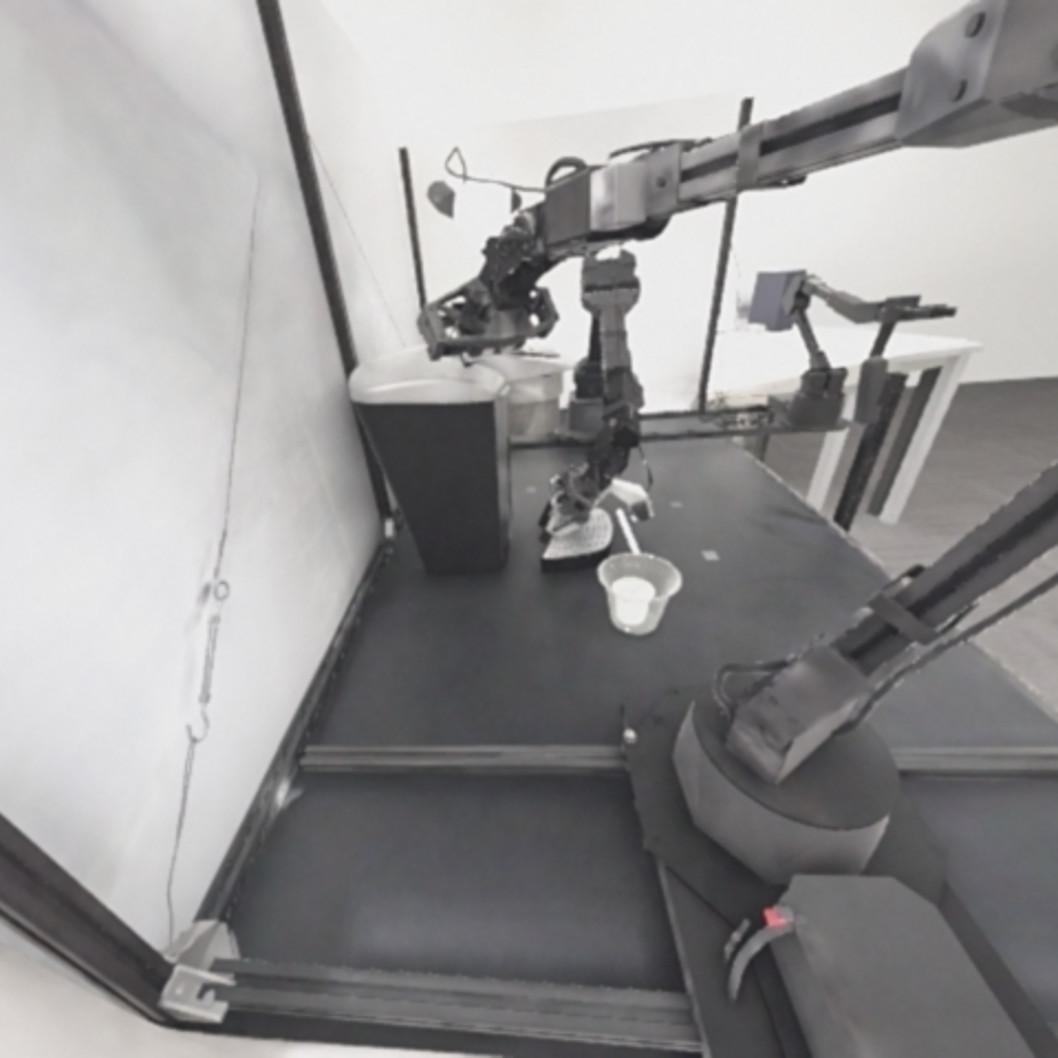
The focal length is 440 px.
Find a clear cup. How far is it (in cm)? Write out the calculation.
Location: (655, 574)
Opposite edges: (612, 620), (653, 555)
Size in the image = √((653 − 612)² + (620 − 555)²) = 77 px
Real size ≈ 10.1 cm
Distance = focal length × real size / size in the image = 440 × 10.1 / 77 = 57.7 cm
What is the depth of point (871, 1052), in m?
0.21
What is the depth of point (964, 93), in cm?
13.0
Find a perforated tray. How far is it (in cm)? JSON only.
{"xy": [591, 523], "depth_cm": 73.6}
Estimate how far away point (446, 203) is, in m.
0.40
